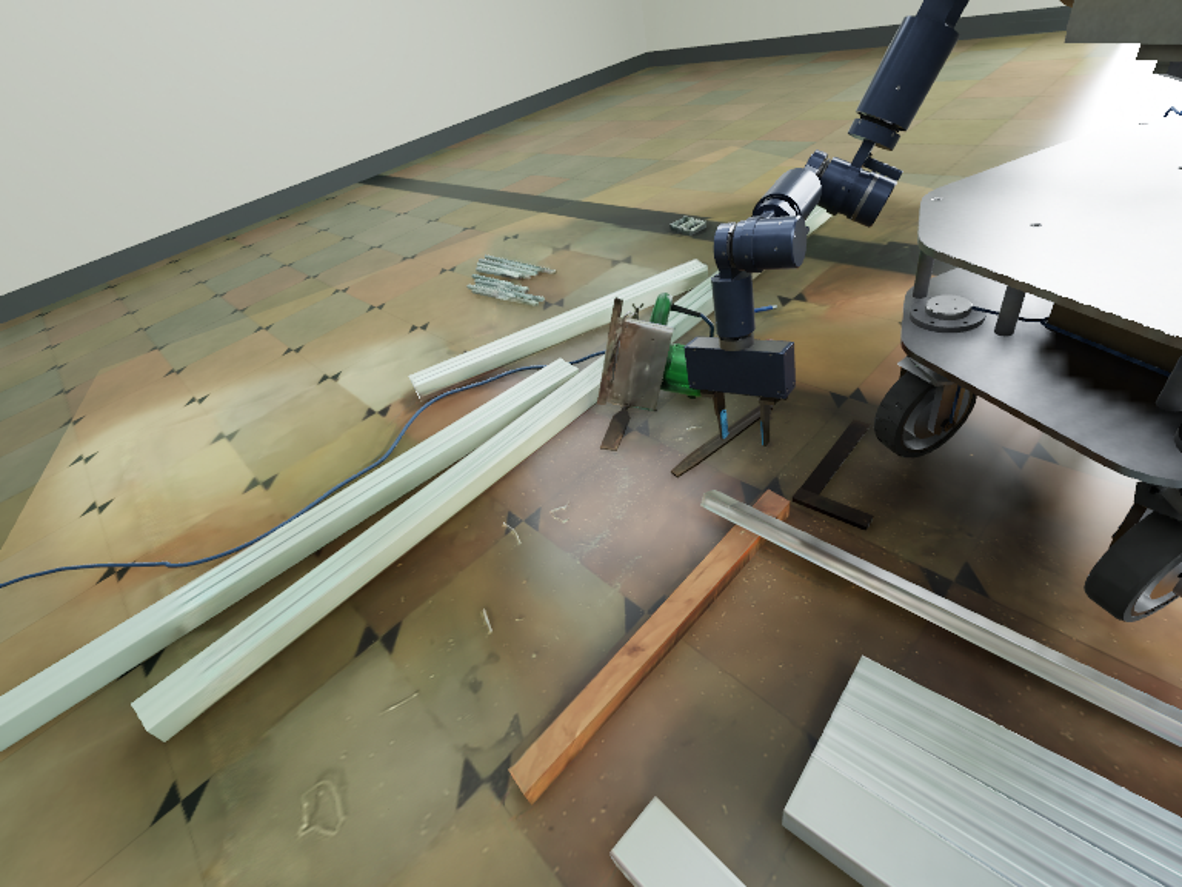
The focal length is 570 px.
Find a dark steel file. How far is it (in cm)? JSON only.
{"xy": [684, 467], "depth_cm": 105.7}
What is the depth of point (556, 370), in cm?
133.7
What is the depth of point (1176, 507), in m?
0.592
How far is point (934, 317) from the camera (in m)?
0.789
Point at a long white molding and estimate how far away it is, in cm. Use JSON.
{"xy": [254, 646], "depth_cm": 89.1}
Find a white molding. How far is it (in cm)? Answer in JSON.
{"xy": [431, 379], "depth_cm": 140.8}
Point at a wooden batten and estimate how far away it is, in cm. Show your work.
Location: (731, 548)
Edge pixels: (520, 787), (755, 533)
Apparent size = √((755 − 520)² + (787 − 533)²) = 346 px
Real size ≈ 47.2 cm
Distance = focal length × real size / apparent size = 570 × 47.2 / 346 = 77.8 cm
